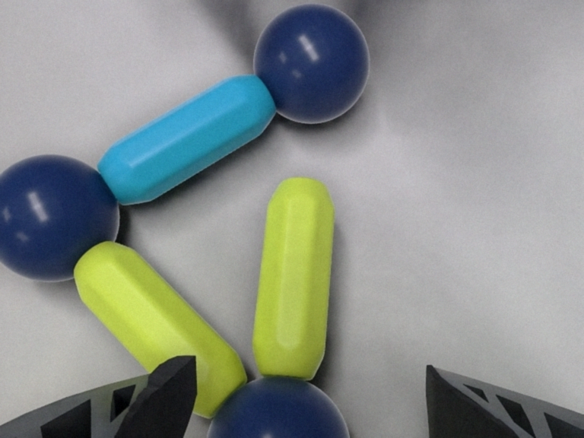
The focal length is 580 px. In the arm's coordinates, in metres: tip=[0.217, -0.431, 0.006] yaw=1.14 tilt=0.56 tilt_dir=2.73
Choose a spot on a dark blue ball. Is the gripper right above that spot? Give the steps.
Dark blue ball: pixel (296, 57)
Spot straight below the gripper: (306, 415)
Gap right in the image ≈ -0.003 m
Gap up in the image ≈ 0.092 m
Image right, in the arm's axes = (cos(yaw), sin(yaw)) = (cos(1.14), sin(1.14)) = (0.418, 0.909)
Image up, in the arm's axes = (-sin(yaw), cos(yaw)) = (-0.909, 0.418)
Move = gap right * image right + gap up * image up = -0.003 * (0.418, 0.909) + 0.092 * (-0.909, 0.418) = (-0.085, 0.036) m
Target = tip + move = (0.217, -0.431) + (-0.085, 0.036) = (0.132, -0.395) m
Length of the move = sqrt((-0.085)^2 + 0.036^2) = 0.092 m
Lined up (within 0.02 m)? 0.092 >= 0.02, so no
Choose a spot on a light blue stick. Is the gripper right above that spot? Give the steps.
Light blue stick: pixel (210, 124)
Spot straight below the gripper: (306, 415)
Gap right in the image ≈ -0.026 m
Gap up in the image ≈ 0.076 m
Image right, in the arm's axes = (cos(yaw), sin(yaw)) = (cos(1.14), sin(1.14)) = (0.418, 0.909)
Image up, in the arm's axes = (-sin(yaw), cos(yaw)) = (-0.909, 0.418)
Move = gap right * image right + gap up * image up = -0.026 * (0.418, 0.909) + 0.076 * (-0.909, 0.418) = (-0.080, 0.008) m
Target = tip + move = (0.217, -0.431) + (-0.080, 0.008) = (0.137, -0.423) m
Length of the move = sqrt((-0.080)^2 + 0.008^2) = 0.080 m
Lined up (within 0.02 m)? 0.080 >= 0.02, so no
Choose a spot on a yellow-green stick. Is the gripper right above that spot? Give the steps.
Yellow-green stick: pixel (307, 255)
Spot straight below the gripper: (306, 415)
Gap right in the image ≈ 0.000 m
Gap up in the image ≈ 0.038 m
Image right, in the arm's axes = (cos(yaw), sin(yaw)) = (cos(1.14), sin(1.14)) = (0.418, 0.909)
Image up, in the arm's axes = (-sin(yaw), cos(yaw)) = (-0.909, 0.418)
Move = gap right * image right + gap up * image up = 0.000 * (0.418, 0.909) + 0.038 * (-0.909, 0.418) = (-0.035, 0.016) m
Target = tip + move = (0.217, -0.431) + (-0.035, 0.016) = (0.182, -0.415) m
Length of the move = sqrt((-0.035)^2 + 0.016^2) = 0.038 m
Lined up (within 0.02 m)? 0.038 >= 0.02, so no
